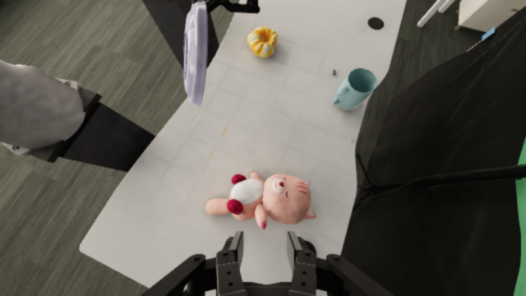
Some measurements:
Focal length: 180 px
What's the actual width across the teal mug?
7.2 cm.
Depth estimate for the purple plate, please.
29.5 cm.
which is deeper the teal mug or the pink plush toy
The teal mug.
